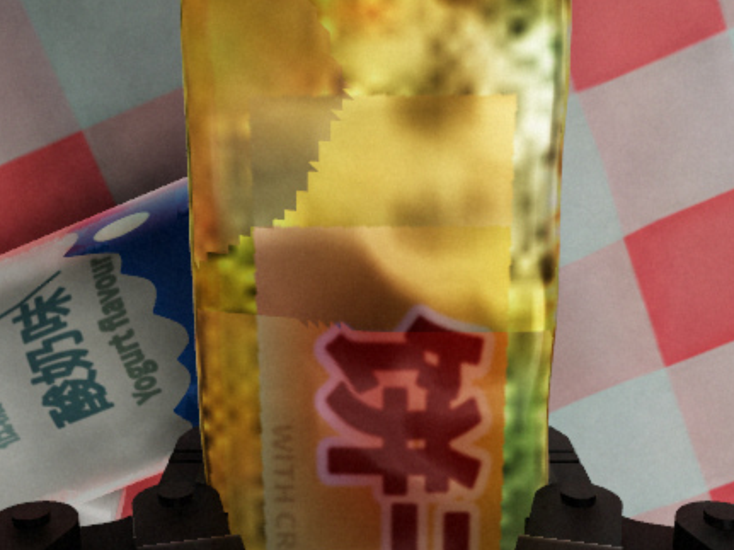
(1) How far away does the spot at pixel (542, 21) sit from the point where this was shot (millimetres)? Reply in plain English.
Solution: The range from the camera to the spot at pixel (542, 21) is 129 mm.
(2) Depth comparison between the spot at pixel (653, 193) and the spot at pixel (392, 16): which is farther? Reply in plain English.
Solution: In terms of distance to the camera, between the spot at pixel (653, 193) and the spot at pixel (392, 16) the larger belongs to the spot at pixel (653, 193).
(3) depth of the spot at pixel (540, 154)
Use millimetres. Reply in plain English.
Solution: The distance from the camera to the spot at pixel (540, 154) is 134 mm.
(4) Is the distance from the camera to the spot at pixel (194, 201) greater than the distance to the spot at pixel (19, 118)?
Solution: No
(5) In three-dimensional space, how far apart are the spot at pixel (542, 21) and the spot at pixel (653, 193) (millimetres)? Reply in plain English.
Solution: Between the spot at pixel (542, 21) and the spot at pixel (653, 193), the distance is 155 mm.
(6) Tell me how far it is between the spot at pixel (586, 334) and the spot at pixel (540, 154). Use millimetres. Reply in plain English.
Solution: As the crow flies, the spot at pixel (586, 334) to the spot at pixel (540, 154) is 159 mm.
(7) Is the separation between the spot at pixel (586, 334) and the camera under 200 mm?
Solution: No
